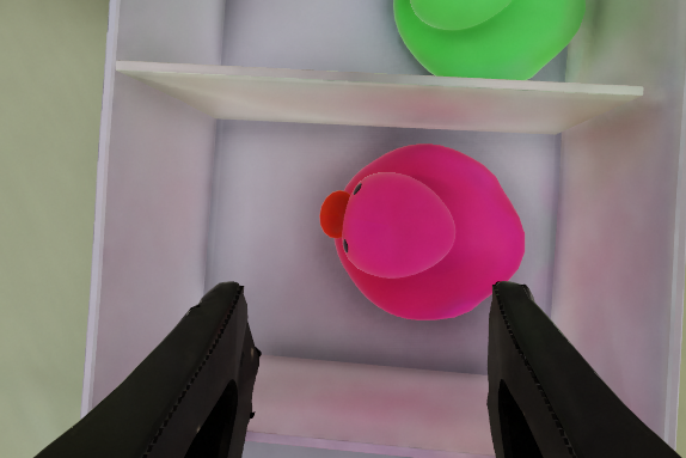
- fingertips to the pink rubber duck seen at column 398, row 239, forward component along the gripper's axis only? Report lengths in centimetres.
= 3.7
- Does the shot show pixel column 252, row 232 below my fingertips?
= no
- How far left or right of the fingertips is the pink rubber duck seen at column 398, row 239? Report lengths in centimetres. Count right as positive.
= 0.6
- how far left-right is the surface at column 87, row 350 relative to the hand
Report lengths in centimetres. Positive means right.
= -5.5
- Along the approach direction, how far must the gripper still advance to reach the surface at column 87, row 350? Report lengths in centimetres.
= 1.0
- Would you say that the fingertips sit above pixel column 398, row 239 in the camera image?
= no
